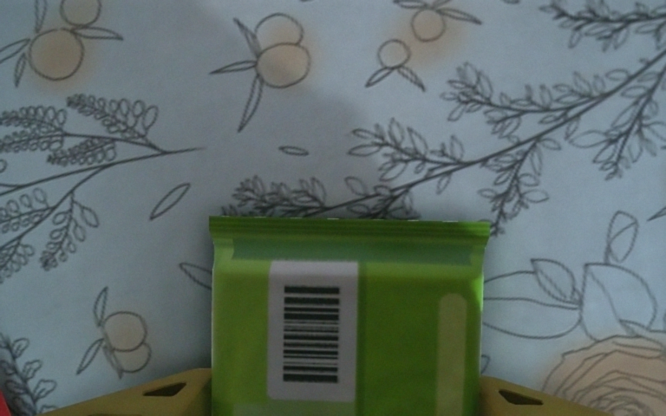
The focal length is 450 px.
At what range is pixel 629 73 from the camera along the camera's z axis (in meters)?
0.09

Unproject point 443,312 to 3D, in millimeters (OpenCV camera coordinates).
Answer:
(19, 18, 77)

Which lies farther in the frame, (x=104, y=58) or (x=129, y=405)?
(x=104, y=58)

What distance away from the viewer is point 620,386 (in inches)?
3.73

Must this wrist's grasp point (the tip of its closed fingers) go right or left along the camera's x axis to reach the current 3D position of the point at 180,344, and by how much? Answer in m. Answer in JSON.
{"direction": "left", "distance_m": 0.035}

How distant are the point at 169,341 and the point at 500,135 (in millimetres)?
82

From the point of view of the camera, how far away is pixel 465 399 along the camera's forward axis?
3.04 inches

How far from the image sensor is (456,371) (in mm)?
77

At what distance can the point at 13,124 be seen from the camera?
0.10 meters

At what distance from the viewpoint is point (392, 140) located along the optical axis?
94mm

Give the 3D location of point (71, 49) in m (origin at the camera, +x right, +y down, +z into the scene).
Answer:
(-0.055, -0.033, 0.095)

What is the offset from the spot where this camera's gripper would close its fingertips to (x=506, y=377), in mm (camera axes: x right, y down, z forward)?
(34, -1, 1)

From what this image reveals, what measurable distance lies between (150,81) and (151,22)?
12 millimetres

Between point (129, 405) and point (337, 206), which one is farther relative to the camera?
point (337, 206)

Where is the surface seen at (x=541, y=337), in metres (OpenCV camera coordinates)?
(0.044, 0.027, 0.095)

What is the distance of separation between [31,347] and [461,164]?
0.10m

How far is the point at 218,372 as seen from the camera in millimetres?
79

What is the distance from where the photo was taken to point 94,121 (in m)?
0.10

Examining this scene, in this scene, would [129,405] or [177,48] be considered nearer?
[129,405]

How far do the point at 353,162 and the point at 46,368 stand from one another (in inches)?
3.17

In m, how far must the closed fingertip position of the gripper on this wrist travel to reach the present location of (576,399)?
0.05

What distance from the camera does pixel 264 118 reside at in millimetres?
95

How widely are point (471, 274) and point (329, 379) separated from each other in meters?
0.03
